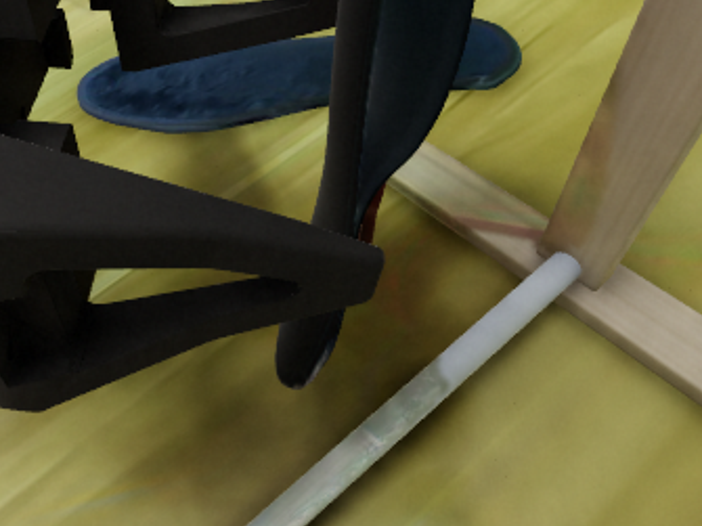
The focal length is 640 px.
[request] Is pixel <97, 191> nearer the camera than pixel <7, 61>, or is it the reverse?
[reply] When pixel <97, 191> and pixel <7, 61> are compared by distance to the camera, the closer is pixel <97, 191>.
[request] Is pixel <663, 250> nearer the camera than pixel <464, 485>, or is it the reverse?
[reply] When pixel <663, 250> and pixel <464, 485> are compared by distance to the camera, the closer is pixel <464, 485>.
[request] how far between pixel <97, 191> and pixel <101, 489>
[reply] distance from pixel <97, 191> to pixel <101, 489> is roughly 19.0 centimeters
[request] Depth to pixel <166, 432>, please.
[reply] Pixel <166, 432> is at a depth of 25.5 centimeters.
[request] How far does the camera sit from pixel <101, 489>?
[reply] The camera sees pixel <101, 489> at a depth of 24.1 centimeters.
[request] please estimate depth for pixel <596, 464>
[reply] Pixel <596, 464> has a depth from the camera of 25.5 centimeters.
